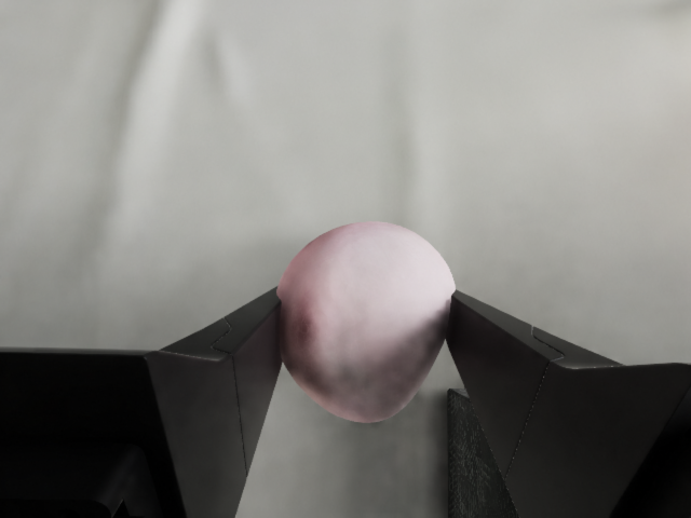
(1) What's the spatial distance between the pink egg near x=344, y=318 and pixel x=174, y=277? Use m.
Solution: 0.127 metres.
(2) Estimate how far from the lens pixel x=584, y=4 is. Use m.
Solution: 0.205 metres.
(3) Where along the depth axis is pixel x=143, y=216, counting from the camera? Use m.
Solution: 0.175 metres.
(4) Estimate the true distance between pixel x=143, y=216 and pixel x=513, y=450. Use m.
Solution: 0.199 metres.
(5) I'm checking: pixel x=376, y=428 further than 0.3 metres from the camera?
Solution: No.
(6) How far back from the lens is the pink egg near x=344, y=318? Use m.
Solution: 0.082 metres.
